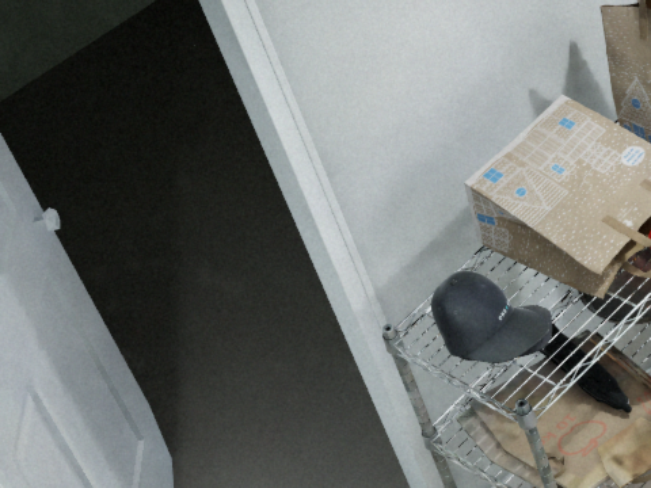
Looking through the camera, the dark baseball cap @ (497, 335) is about 4.4 m away.
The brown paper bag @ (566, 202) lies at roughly 4.5 m from the camera.
